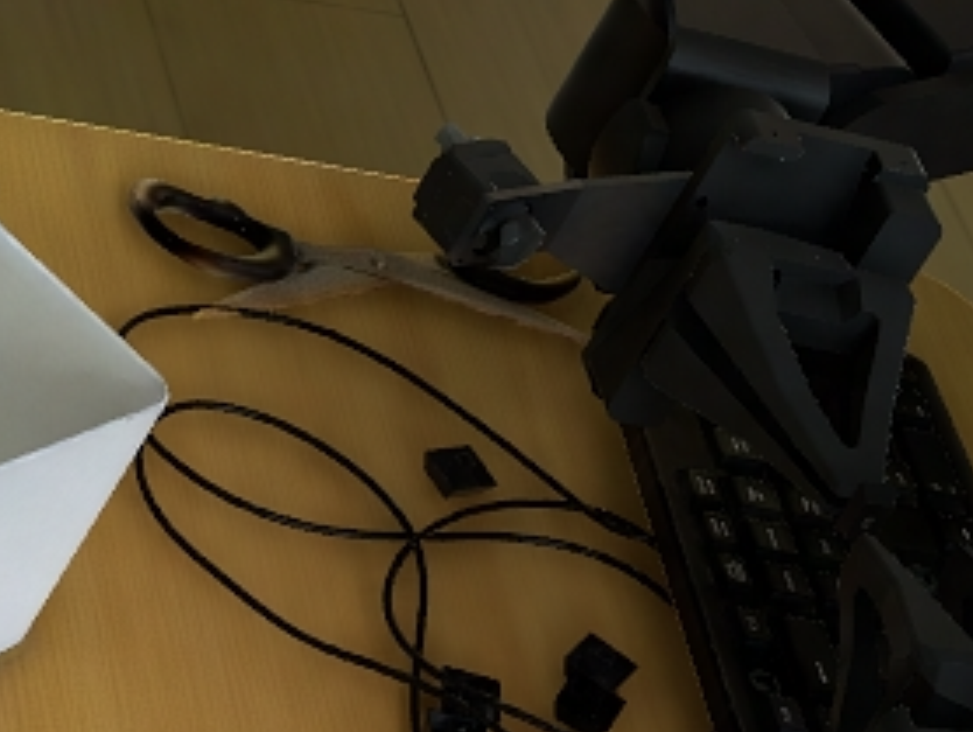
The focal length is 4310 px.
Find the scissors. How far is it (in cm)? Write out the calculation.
Location: (474, 281)
Opposite edges: (147, 233), (563, 323)
Span in the image = √((563 − 147)² + (323 − 233)²) = 426 px
True span ≈ 14.3 cm
Depth = focal length × true span ÷ span in the image = 4310 × 14.3 ÷ 426 = 144.7 cm
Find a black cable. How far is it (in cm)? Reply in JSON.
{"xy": [631, 534], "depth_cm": 132.9}
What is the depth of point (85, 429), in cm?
117.9
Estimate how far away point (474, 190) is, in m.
1.20
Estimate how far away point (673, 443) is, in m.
1.36
